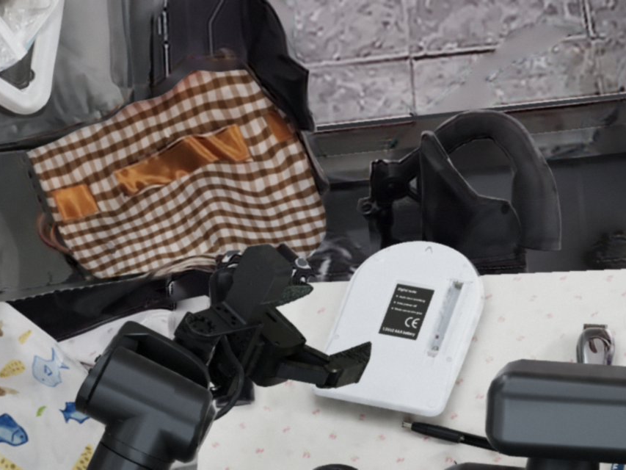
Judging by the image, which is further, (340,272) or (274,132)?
(340,272)

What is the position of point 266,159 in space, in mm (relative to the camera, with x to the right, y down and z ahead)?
(-67, -108, 3759)

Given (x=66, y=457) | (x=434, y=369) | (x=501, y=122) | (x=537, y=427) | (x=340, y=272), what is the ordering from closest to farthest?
(x=537, y=427) < (x=434, y=369) < (x=66, y=457) < (x=501, y=122) < (x=340, y=272)

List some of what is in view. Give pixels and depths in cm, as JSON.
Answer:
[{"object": "black upright appliance", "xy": [415, 186], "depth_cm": 362.8}, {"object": "checkered bag", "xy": [180, 187], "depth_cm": 369.8}]

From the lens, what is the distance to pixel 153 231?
3661mm

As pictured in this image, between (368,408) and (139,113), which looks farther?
(139,113)

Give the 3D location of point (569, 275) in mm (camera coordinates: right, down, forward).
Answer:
(292, 45, 2965)

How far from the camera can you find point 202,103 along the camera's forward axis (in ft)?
12.300

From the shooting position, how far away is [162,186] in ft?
12.145

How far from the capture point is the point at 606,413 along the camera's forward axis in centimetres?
227.9

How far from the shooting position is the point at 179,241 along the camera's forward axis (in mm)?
3656

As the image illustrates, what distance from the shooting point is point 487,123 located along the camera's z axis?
3565 mm

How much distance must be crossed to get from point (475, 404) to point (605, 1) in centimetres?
189.1

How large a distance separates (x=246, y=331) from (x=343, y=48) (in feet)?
6.628

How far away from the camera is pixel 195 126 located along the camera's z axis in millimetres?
3745

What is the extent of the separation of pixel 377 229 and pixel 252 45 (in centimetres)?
42.4

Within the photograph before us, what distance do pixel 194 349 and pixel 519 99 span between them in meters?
1.990

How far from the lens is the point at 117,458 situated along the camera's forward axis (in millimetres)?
2541
